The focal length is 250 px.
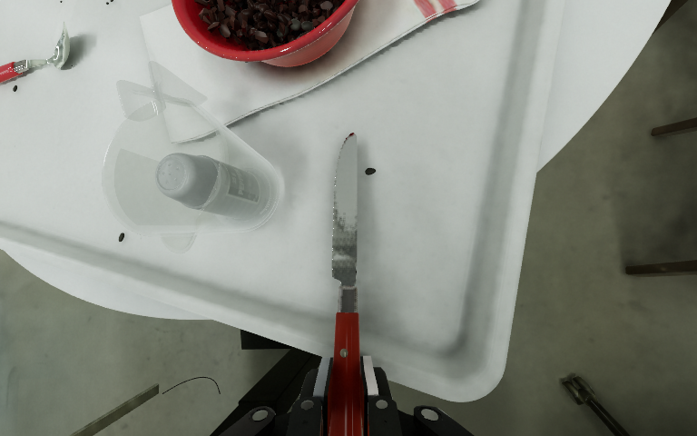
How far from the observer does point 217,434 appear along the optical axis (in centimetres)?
40.4

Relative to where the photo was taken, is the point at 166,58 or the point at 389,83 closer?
the point at 389,83

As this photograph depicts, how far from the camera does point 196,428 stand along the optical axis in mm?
991

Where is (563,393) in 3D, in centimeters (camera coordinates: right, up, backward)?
(65.3, -53.4, -76.9)

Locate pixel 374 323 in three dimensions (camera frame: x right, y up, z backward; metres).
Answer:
(0.020, -0.081, -0.194)

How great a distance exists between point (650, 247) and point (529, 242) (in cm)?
32.4

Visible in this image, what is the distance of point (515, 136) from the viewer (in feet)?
0.556

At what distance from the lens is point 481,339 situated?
0.161 metres

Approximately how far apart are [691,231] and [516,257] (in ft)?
3.552

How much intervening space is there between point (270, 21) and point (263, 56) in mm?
67

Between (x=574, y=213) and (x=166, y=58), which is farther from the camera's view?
(x=574, y=213)

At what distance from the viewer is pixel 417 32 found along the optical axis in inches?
8.26

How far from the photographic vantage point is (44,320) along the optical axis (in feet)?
3.914

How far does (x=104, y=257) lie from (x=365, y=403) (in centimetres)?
27.4

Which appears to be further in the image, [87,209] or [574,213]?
[574,213]

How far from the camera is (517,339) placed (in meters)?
0.807

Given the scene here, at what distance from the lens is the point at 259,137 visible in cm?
23.0
